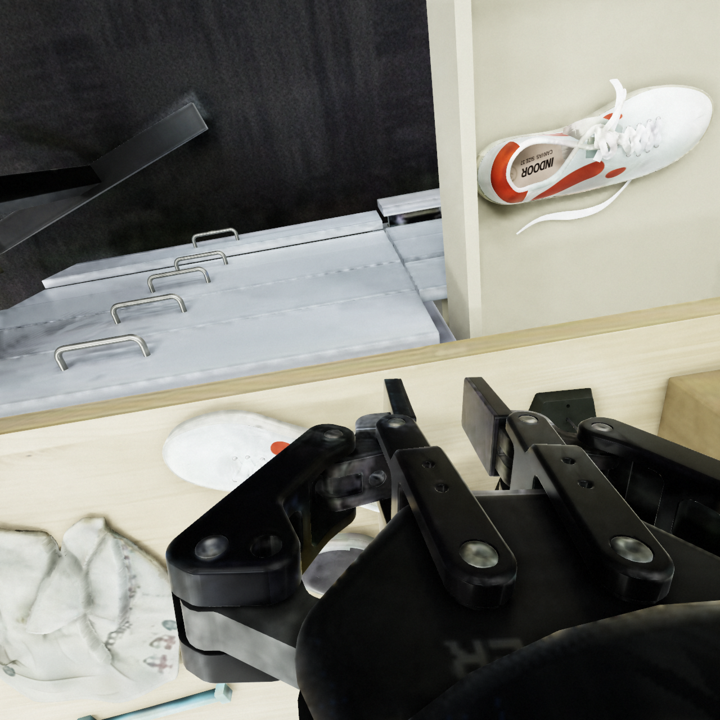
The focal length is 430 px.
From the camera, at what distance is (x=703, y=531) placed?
0.105 metres

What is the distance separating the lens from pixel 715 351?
1.346ft

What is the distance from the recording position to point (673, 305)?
0.423 metres

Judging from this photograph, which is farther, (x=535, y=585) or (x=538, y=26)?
(x=538, y=26)

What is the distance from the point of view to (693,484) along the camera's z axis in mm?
99

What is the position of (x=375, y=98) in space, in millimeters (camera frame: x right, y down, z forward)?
(38, -642, 1058)

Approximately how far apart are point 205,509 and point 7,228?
1031mm

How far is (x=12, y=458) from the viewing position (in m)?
0.425

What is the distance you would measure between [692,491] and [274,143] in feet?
3.887

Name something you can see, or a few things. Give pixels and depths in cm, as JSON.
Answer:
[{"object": "white shoe", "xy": [567, 167], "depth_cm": 42.6}]

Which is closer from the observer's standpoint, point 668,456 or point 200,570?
point 200,570

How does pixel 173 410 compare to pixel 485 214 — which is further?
pixel 485 214

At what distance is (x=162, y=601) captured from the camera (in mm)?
514

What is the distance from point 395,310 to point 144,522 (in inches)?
14.47

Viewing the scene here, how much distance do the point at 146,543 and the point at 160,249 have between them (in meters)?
0.806

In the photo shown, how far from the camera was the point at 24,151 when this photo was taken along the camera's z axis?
3.513 ft

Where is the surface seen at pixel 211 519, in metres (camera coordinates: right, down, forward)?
(-0.029, 0.031, 0.084)

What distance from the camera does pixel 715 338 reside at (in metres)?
0.404
